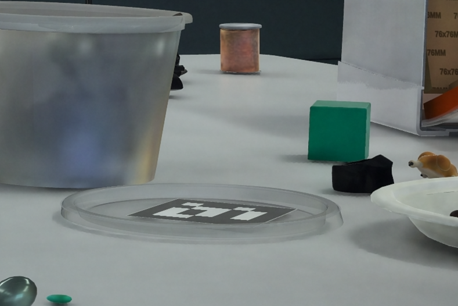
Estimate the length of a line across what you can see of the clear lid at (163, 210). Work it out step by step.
Physical size ≈ 11.4 cm
Edges: (61, 209), (341, 214)
Size in the image = √((341 − 61)² + (214 − 209)²) = 280 px
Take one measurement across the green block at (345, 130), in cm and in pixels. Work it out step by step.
Physical size ≈ 3.3 cm
Edges: (308, 129), (369, 132)
Size in the image = √((369 − 308)² + (132 − 129)²) = 61 px
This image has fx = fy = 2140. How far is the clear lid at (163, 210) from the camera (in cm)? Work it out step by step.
Depth = focal length × physical size ÷ size in the image = 2140 × 11.4 ÷ 280 = 87.1 cm
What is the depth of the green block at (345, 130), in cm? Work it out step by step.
Depth = focal length × physical size ÷ size in the image = 2140 × 3.3 ÷ 61 = 115.8 cm
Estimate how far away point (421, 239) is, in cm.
86.4
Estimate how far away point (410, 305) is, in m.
0.73
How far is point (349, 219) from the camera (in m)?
0.91
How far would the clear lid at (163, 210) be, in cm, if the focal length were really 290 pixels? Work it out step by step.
Depth = focal length × physical size ÷ size in the image = 290 × 11.4 ÷ 280 = 11.8 cm
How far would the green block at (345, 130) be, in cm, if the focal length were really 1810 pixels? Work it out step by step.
Depth = focal length × physical size ÷ size in the image = 1810 × 3.3 ÷ 61 = 97.9 cm
